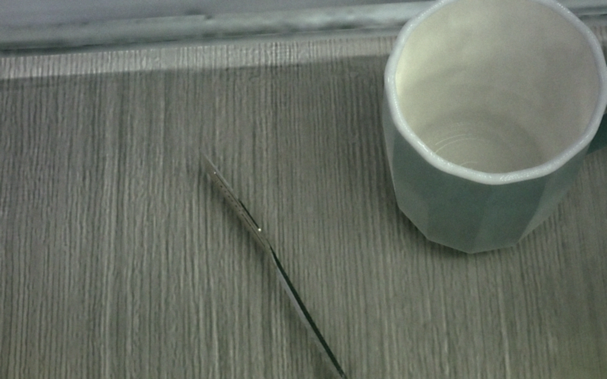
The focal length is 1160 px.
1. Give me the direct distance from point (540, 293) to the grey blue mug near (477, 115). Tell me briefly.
Just about 9 cm.
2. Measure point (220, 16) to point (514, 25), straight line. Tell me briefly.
About 20 cm, straight-line.
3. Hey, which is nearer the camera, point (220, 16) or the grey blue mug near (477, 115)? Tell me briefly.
Should be the grey blue mug near (477, 115).
